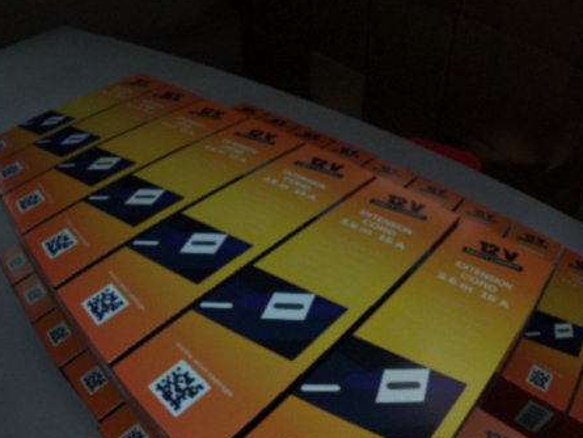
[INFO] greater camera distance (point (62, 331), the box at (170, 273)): Point (62, 331)
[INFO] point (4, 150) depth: 26.9 cm
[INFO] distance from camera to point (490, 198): 55.3 cm
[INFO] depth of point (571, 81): 101.4 cm
